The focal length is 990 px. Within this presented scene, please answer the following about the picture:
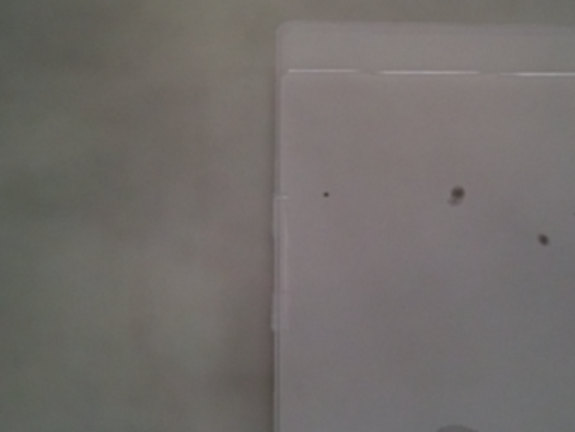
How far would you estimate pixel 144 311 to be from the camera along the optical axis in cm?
18.6

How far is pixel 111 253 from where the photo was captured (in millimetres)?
193

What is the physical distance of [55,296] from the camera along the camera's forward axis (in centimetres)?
18.8

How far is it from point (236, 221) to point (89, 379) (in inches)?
1.66

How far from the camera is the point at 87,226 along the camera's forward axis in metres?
0.20

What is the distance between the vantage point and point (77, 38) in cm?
22.3

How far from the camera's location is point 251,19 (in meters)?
0.23

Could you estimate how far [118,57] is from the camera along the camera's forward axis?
22.0 centimetres

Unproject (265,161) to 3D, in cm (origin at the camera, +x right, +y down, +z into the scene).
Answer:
(-0.5, -1.1, 20.6)

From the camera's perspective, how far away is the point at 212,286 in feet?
0.62

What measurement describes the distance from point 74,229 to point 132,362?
0.03 meters

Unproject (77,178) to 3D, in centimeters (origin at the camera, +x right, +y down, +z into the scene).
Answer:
(-4.3, -0.8, 20.2)

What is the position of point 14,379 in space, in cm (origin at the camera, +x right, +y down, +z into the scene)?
(-4.9, 2.9, 17.9)

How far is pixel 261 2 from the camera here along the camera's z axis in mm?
230
